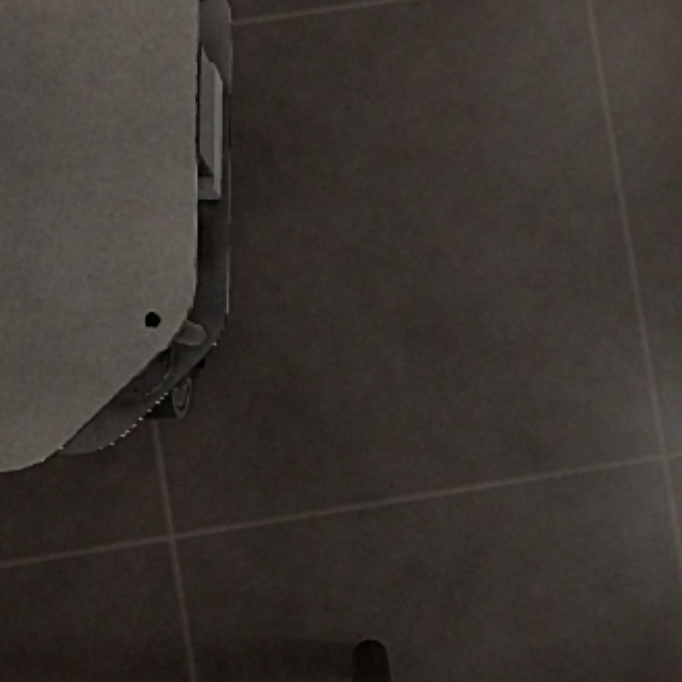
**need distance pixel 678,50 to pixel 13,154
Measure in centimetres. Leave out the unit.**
80.5

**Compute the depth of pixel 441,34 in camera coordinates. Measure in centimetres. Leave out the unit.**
107.1

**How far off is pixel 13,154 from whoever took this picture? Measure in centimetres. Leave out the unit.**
65.3

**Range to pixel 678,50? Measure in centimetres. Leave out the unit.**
106.8

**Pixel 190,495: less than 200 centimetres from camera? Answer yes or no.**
Yes

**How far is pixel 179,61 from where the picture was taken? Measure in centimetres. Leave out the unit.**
65.6

